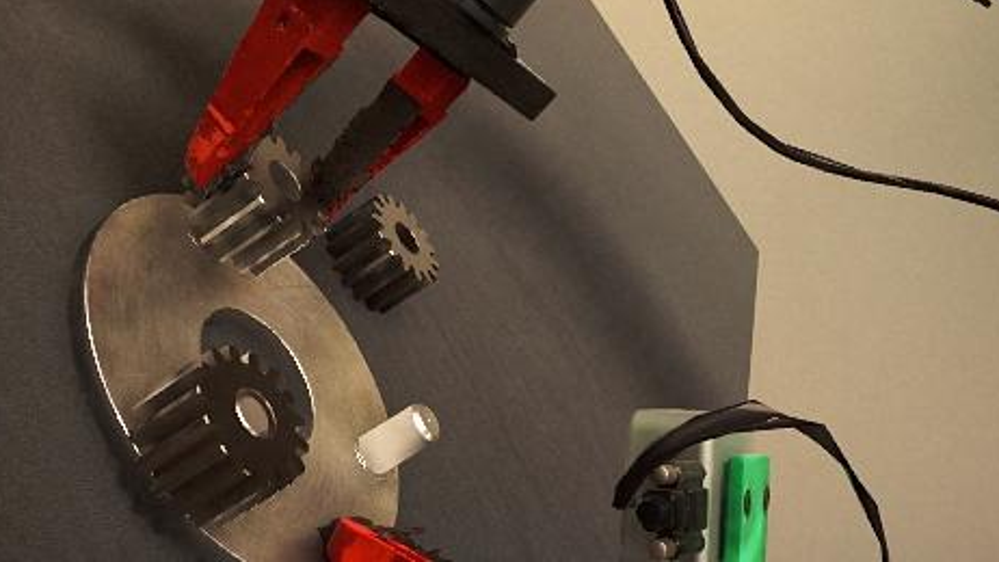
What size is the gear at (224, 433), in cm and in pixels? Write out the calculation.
Real span ≈ 4.5 cm
Opposite edges: (151, 482), (289, 391)
Apparent span = √((289 − 151)² + (482 − 391)²) = 165 px
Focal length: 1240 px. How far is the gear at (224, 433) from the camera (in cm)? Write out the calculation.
Depth = focal length × real span / apparent span = 1240 × 4.5 / 165 = 33.8 cm
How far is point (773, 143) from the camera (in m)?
0.611
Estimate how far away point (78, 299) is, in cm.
34.5
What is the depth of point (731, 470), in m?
0.319
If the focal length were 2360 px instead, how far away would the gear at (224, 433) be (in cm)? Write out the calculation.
Depth = focal length × real span / apparent span = 2360 × 4.5 / 165 = 64.4 cm
